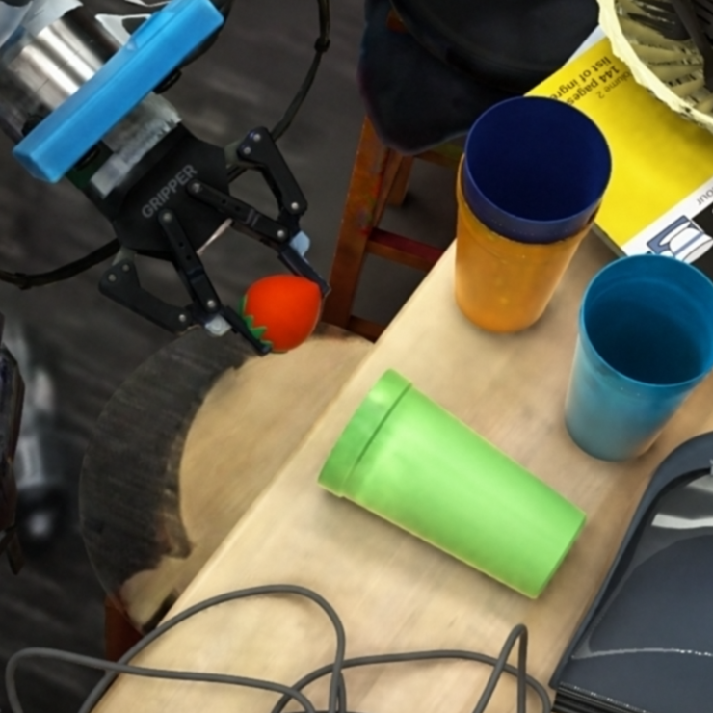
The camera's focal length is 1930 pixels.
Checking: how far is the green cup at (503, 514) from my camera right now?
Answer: 116.1 cm
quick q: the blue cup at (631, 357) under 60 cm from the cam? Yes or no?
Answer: No
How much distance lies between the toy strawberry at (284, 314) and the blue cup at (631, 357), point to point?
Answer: 24.8 cm
